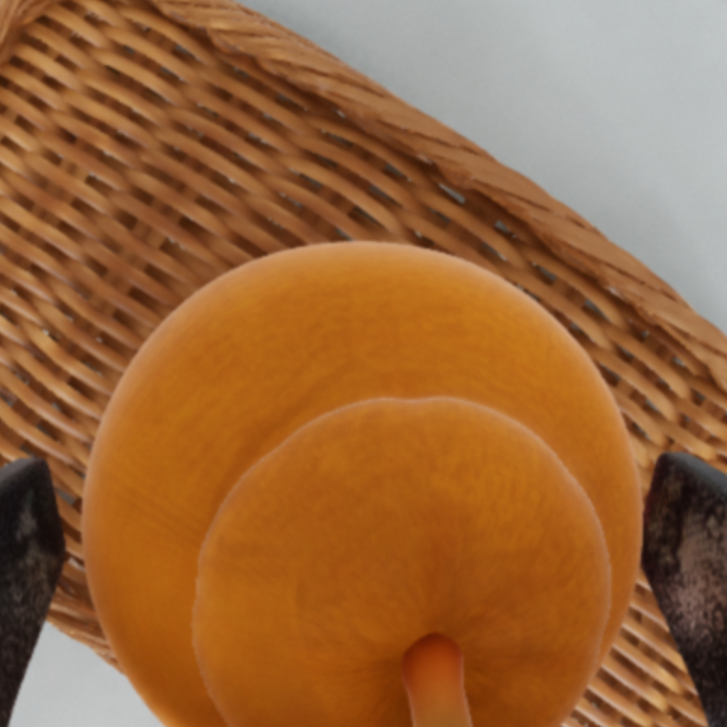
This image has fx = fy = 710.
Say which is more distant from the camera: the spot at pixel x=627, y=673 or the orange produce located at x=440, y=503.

spot at pixel x=627, y=673

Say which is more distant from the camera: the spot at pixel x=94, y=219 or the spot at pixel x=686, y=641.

spot at pixel x=94, y=219

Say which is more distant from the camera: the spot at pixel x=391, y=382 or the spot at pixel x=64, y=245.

spot at pixel x=64, y=245

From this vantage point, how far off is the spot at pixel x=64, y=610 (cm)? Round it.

12

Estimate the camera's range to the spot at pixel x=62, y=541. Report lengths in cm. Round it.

11

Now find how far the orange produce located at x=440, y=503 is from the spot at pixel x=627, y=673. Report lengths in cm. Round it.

11

